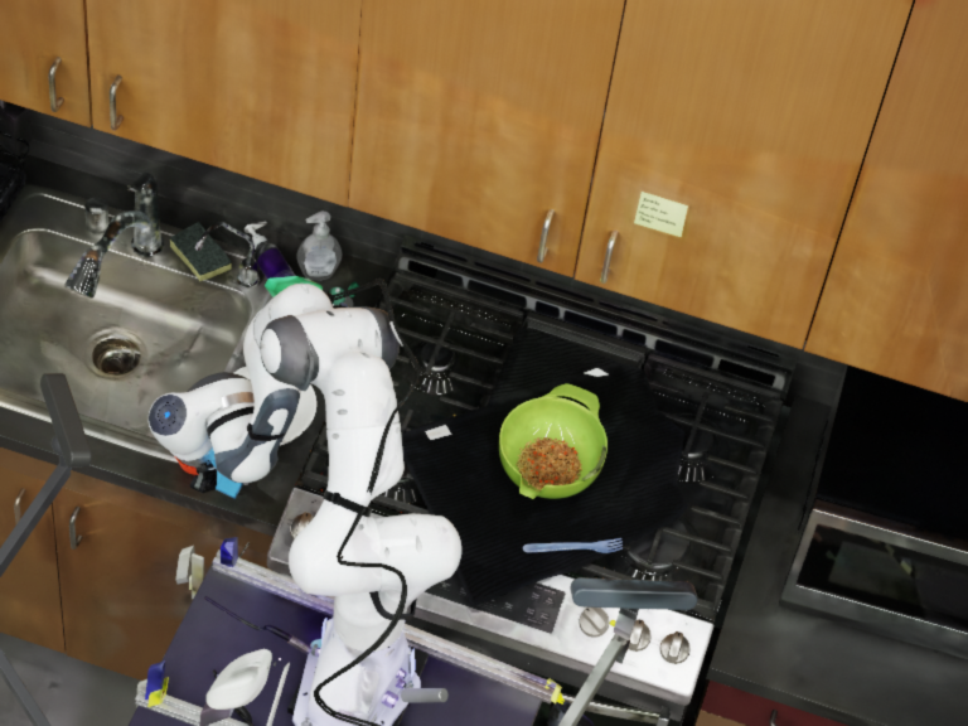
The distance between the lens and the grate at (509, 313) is 15 ft.
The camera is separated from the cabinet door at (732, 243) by 13 ft.
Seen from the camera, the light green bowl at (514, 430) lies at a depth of 14 ft.
